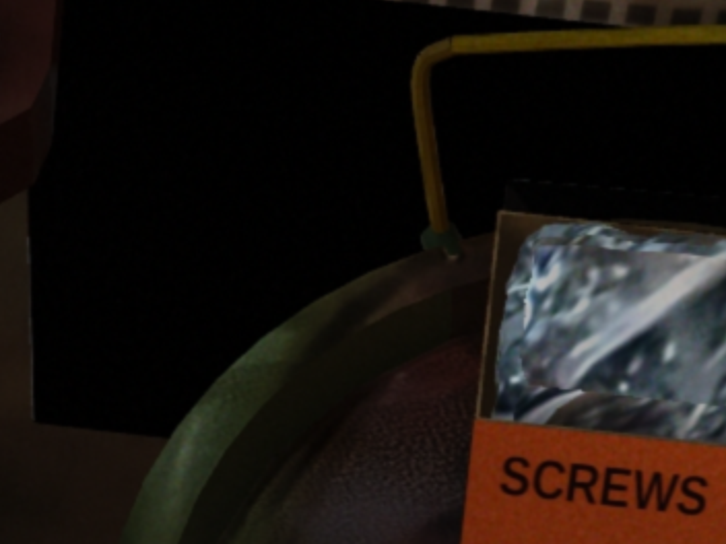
the point at (x=149, y=295) depth (from camera): 1270 millimeters
3D dist the point at (x=524, y=219) to the point at (x=603, y=297): 39 millimeters
the point at (x=467, y=227) camera range: 1229 millimeters
